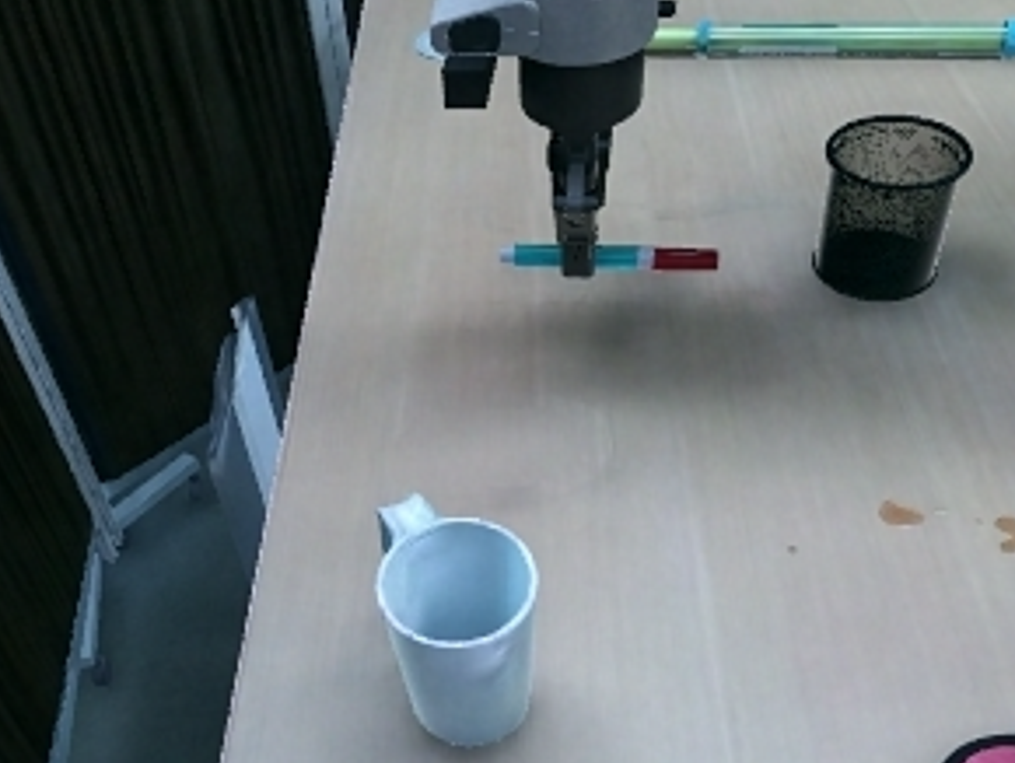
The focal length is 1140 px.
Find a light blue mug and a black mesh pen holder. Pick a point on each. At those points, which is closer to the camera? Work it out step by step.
Light blue mug: pixel (463, 575), depth: about 59.8 cm
Black mesh pen holder: pixel (904, 225), depth: about 75.0 cm
Comparison: 59.8 < 75.0
Answer: light blue mug
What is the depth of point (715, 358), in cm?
77.8
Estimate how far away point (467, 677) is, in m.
0.540
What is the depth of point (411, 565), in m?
0.581
